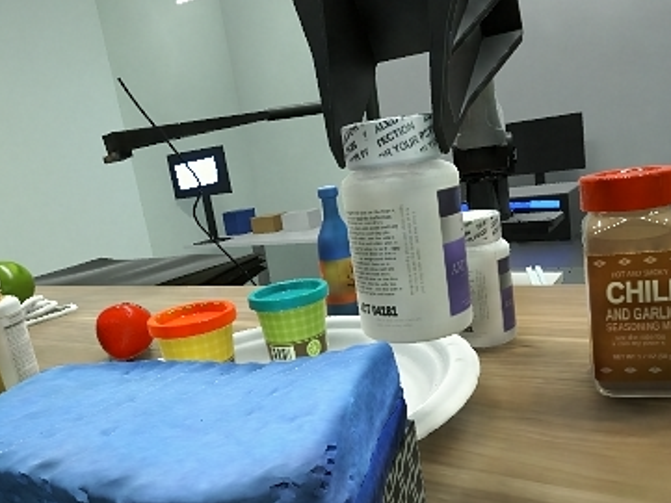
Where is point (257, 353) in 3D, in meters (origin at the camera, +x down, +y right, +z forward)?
(0.072, -0.053, 0.397)

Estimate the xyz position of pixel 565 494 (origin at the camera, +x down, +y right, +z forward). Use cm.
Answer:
(9.0, 8.6, 20.4)

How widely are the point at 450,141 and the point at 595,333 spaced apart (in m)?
0.13

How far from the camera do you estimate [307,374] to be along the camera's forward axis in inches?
5.18

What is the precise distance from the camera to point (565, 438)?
0.789 ft

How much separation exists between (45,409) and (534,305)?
0.36 m

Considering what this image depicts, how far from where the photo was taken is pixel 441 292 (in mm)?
209

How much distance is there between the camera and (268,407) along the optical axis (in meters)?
0.12

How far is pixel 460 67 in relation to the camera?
0.22 metres

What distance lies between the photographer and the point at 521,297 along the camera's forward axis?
0.45 metres

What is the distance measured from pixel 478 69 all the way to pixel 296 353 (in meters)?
0.20

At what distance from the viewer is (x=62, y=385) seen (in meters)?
0.17

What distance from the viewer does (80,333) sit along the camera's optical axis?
57.2 centimetres

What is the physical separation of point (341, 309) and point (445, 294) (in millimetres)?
264
